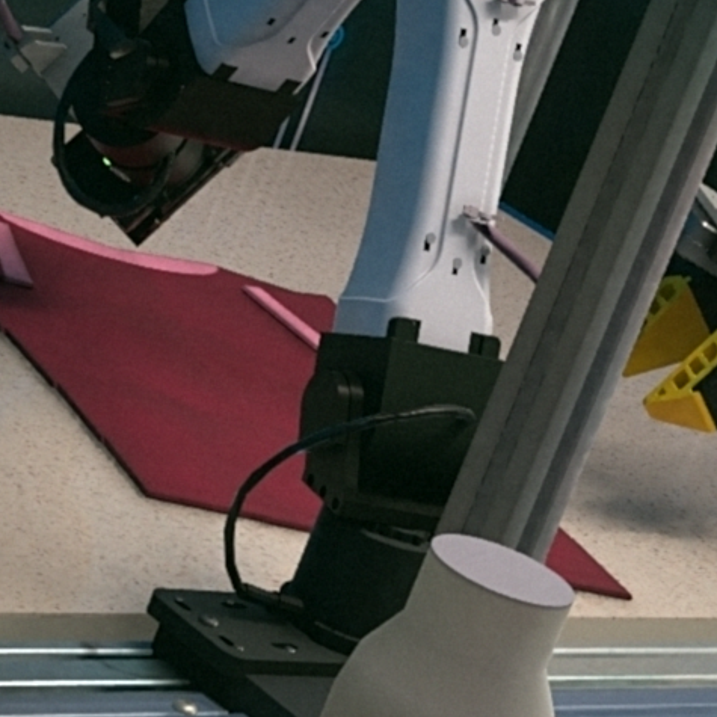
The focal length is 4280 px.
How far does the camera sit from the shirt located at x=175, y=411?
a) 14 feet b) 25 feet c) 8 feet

c)

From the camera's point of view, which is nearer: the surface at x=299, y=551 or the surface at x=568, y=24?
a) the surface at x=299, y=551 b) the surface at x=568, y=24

a)

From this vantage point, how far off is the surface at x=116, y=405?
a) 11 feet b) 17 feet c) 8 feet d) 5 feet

c)

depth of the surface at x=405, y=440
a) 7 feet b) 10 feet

a)

